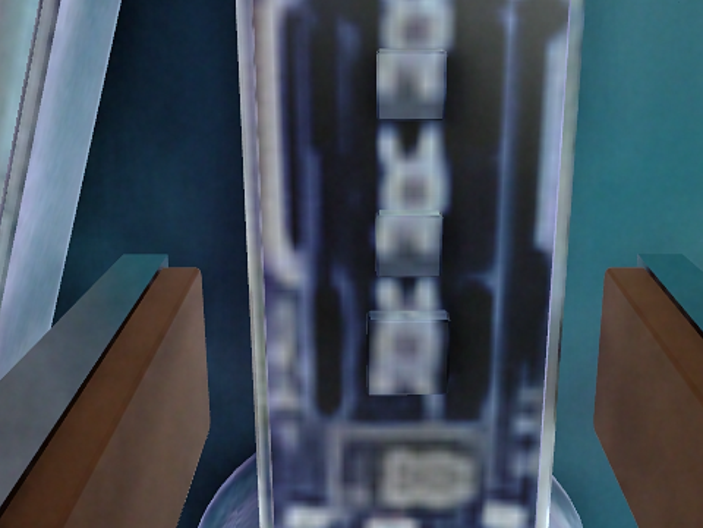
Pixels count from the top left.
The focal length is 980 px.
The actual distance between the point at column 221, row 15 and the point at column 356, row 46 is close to 3.7cm.
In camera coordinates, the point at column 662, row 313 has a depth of 7.0cm.
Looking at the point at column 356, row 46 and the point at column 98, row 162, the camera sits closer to the point at column 356, row 46.
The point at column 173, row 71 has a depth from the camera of 10.6cm.
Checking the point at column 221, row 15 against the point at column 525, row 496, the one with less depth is the point at column 525, row 496.
